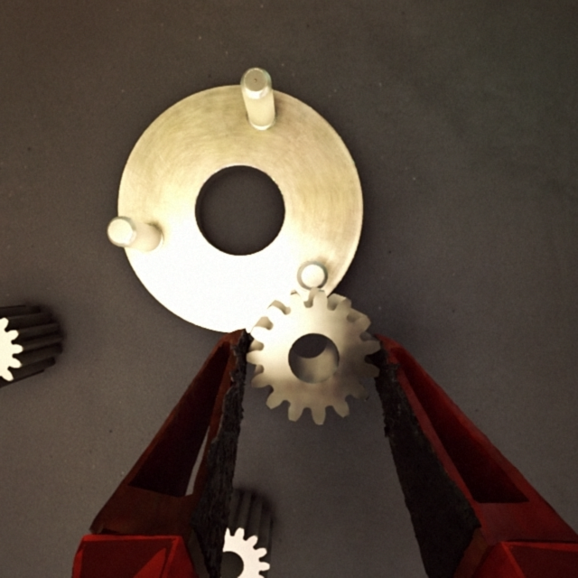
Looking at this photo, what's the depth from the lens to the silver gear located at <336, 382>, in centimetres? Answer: 8.4
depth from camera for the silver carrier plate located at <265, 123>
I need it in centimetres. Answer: 14.5
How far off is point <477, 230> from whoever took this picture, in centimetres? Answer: 15.7
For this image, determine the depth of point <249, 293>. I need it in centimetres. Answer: 15.2
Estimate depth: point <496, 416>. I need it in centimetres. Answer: 16.1
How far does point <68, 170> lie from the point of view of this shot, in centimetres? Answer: 15.9
